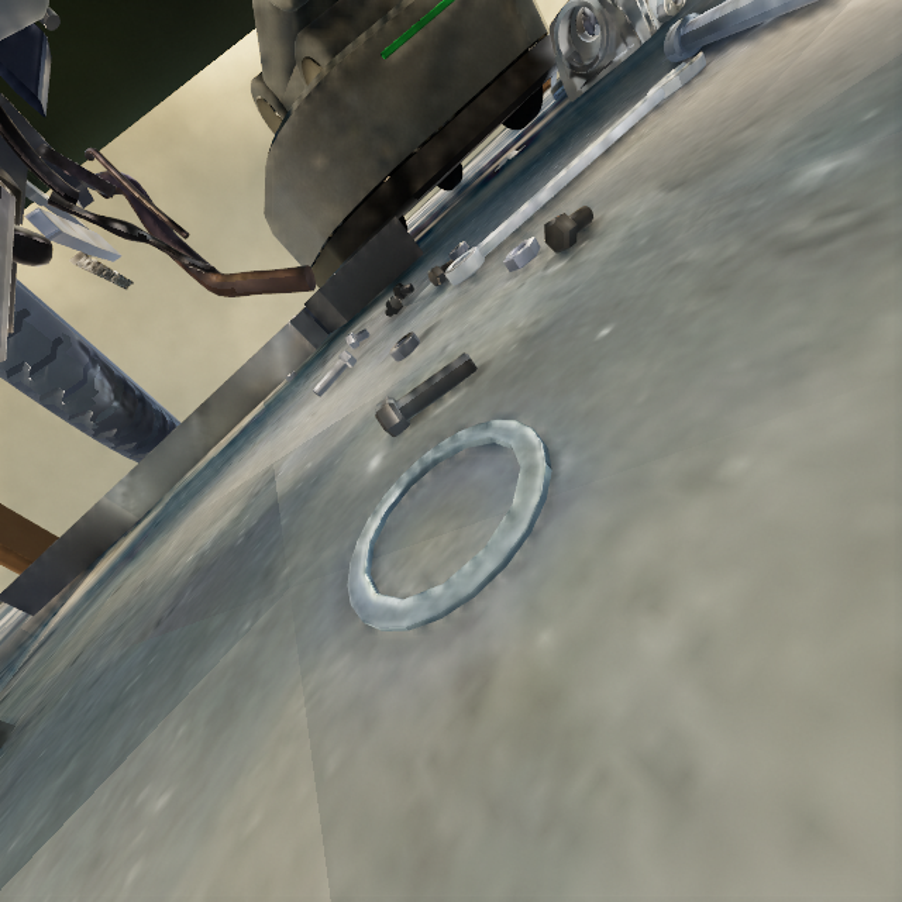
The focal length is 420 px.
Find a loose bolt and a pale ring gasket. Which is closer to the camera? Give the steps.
Loose bolt: pixel (429, 392), depth ~ 10.8 cm
Pale ring gasket: pixel (399, 613), depth ~ 5.7 cm
Comparison: 5.7 < 10.8
Closer to the camera: pale ring gasket
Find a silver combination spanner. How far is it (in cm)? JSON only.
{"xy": [467, 260], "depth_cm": 19.7}
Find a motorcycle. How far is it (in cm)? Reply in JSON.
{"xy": [102, 406], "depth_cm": 54.3}
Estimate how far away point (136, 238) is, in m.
0.433
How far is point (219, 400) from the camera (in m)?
0.464
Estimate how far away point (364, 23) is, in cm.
69.9
